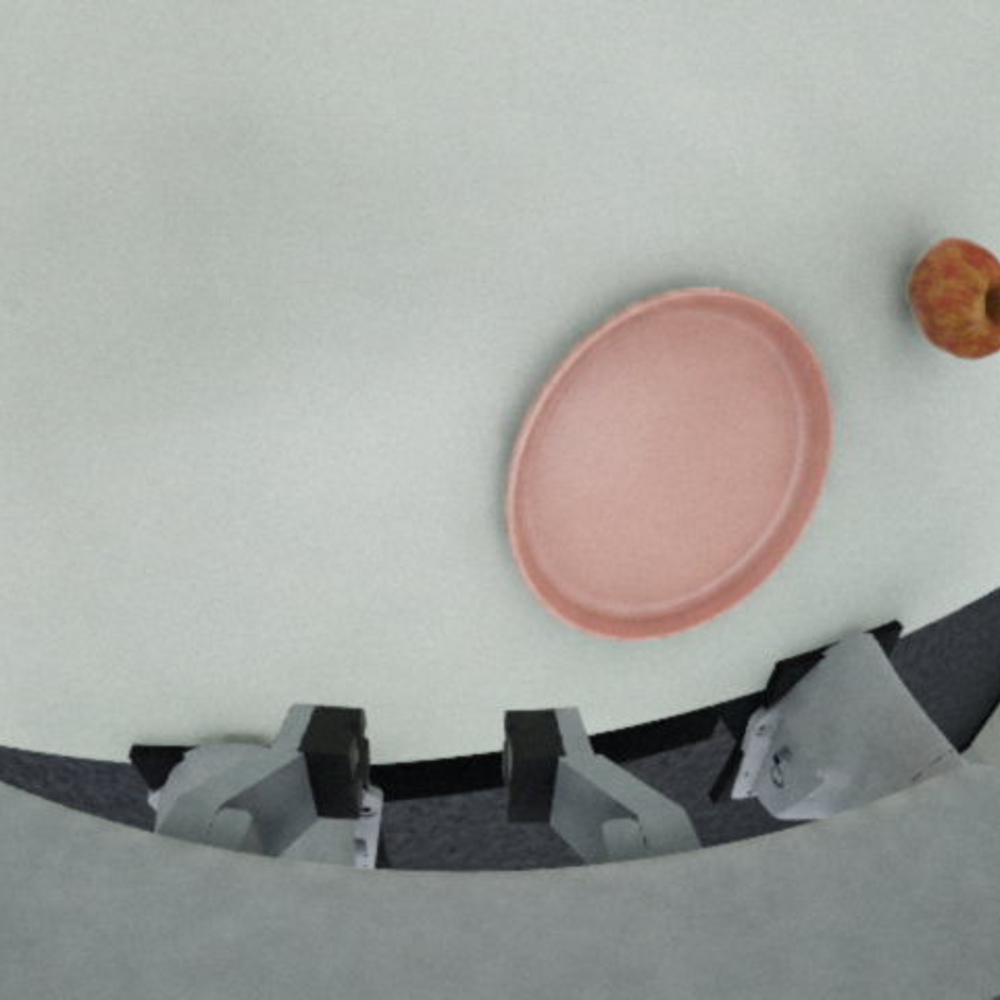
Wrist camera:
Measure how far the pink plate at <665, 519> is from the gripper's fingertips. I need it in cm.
21 cm away.
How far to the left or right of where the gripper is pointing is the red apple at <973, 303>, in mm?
Approximately 289 mm to the right.
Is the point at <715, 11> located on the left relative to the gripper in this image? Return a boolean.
False
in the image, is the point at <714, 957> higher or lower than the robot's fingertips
In the image, the point at <714, 957> appears lower than the robot's fingertips.
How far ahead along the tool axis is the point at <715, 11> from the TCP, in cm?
13 cm forward.
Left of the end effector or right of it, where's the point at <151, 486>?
I'd say left.
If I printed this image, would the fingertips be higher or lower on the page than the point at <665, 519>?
In the image, the fingertips appear lower than the point at <665, 519>.
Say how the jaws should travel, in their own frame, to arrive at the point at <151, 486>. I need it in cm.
Shift 15 cm to the left, 2 cm up and 14 cm forward.
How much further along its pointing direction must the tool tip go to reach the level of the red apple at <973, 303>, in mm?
Estimated 115 mm.
